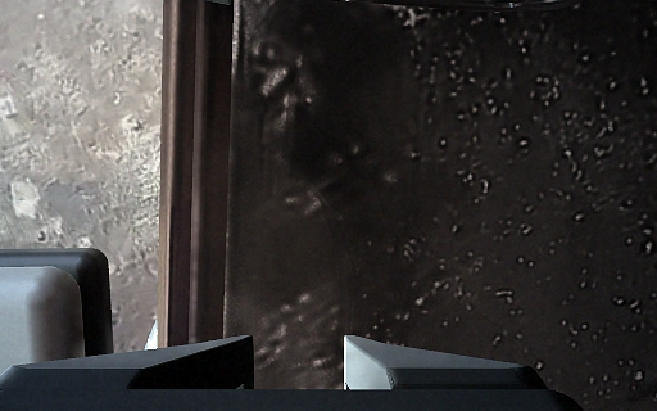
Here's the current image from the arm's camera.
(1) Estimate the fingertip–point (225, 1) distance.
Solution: 10.5 centimetres.
